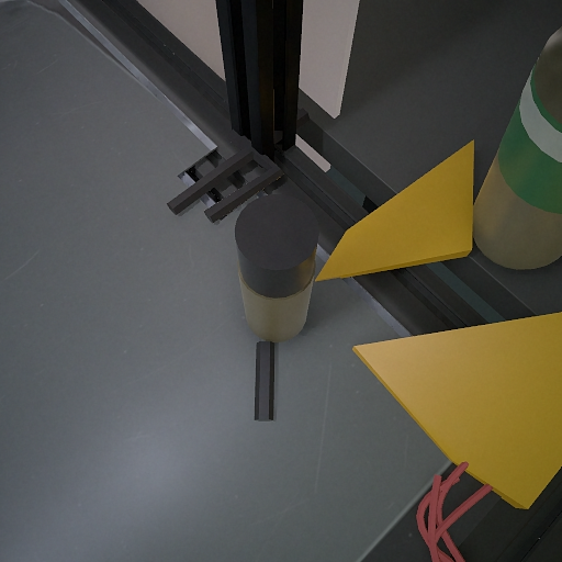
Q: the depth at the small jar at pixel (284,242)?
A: Around 19.7 centimetres
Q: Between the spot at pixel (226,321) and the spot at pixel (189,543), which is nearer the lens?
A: The spot at pixel (189,543)
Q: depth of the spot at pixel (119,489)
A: Around 26.0 centimetres
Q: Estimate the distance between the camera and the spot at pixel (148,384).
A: Around 27.9 centimetres
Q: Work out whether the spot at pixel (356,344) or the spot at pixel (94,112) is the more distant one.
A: The spot at pixel (94,112)
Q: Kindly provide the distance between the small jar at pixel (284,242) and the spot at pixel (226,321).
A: Around 10.7 centimetres
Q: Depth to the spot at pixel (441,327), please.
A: Around 29.8 centimetres
